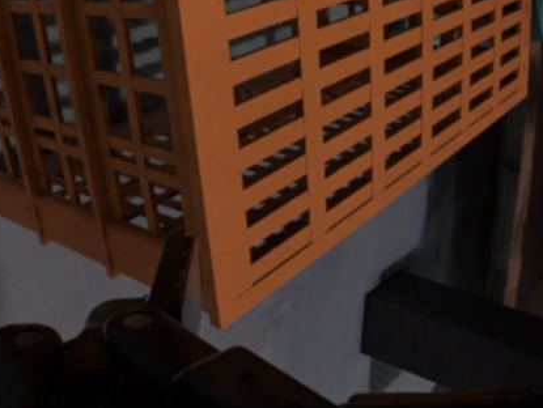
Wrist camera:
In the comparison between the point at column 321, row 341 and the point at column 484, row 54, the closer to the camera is the point at column 484, row 54.
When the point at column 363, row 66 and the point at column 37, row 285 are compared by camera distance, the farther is the point at column 37, row 285.
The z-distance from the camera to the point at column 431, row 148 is 513 mm.
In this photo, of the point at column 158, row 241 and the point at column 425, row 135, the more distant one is the point at column 425, row 135.
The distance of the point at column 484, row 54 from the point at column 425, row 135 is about 118 mm.
